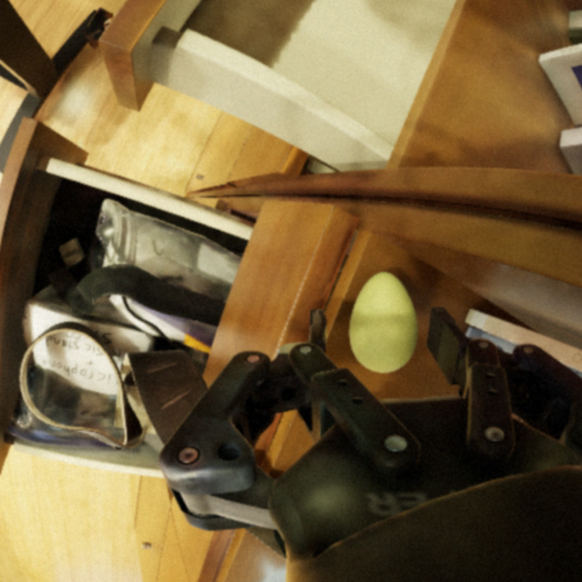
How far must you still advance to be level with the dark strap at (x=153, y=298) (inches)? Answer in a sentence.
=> The fingertips would come level with the dark strap at (x=153, y=298) after a forward move of 3.7 in.
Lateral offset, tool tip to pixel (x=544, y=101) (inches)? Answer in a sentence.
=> To line the gripper up with pixel (x=544, y=101), it needs to move 6.8 in to the right.
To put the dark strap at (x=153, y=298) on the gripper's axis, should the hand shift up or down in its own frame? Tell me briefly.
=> Move the gripper down.
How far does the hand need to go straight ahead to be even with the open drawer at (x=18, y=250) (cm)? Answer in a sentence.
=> Along the tool axis, the open drawer at (x=18, y=250) sits beyond the tool tip by 7.8 cm.
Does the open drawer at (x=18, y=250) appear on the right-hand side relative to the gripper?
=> nope
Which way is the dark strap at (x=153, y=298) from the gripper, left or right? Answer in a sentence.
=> Horizontally, the dark strap at (x=153, y=298) is offset from the gripper to the left.
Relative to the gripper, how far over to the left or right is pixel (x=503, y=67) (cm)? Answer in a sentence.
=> Laterally, pixel (x=503, y=67) lies away from the gripper tips by 11.1 cm to the right.
